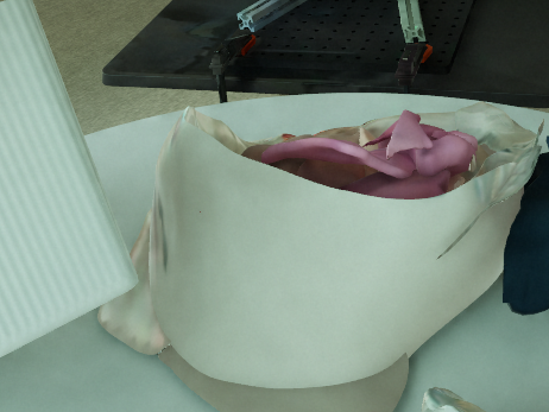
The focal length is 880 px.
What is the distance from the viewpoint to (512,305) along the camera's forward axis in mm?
640

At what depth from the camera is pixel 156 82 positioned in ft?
3.83

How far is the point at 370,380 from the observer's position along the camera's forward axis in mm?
654

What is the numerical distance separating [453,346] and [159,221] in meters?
0.26

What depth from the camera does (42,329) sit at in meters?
0.47

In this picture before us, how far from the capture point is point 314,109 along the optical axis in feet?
3.38

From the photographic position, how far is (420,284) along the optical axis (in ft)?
2.16

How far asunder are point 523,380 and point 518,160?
171 millimetres

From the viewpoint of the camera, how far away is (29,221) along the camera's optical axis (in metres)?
0.46

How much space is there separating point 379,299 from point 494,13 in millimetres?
680

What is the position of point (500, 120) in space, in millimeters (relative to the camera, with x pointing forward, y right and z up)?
(791, 200, 76)

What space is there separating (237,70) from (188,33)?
15.5 centimetres

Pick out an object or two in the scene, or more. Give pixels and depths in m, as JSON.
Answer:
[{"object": "white bag", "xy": [303, 328], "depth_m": 0.643}, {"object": "pink cloth", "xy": [409, 163], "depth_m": 0.745}]

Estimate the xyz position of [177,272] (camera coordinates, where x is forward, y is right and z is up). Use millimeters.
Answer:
(679, -75, -52)

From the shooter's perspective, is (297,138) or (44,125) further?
(297,138)

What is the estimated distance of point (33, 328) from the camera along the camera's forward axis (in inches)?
18.20

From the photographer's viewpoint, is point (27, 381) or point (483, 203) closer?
point (483, 203)

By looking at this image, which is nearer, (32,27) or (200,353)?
(32,27)
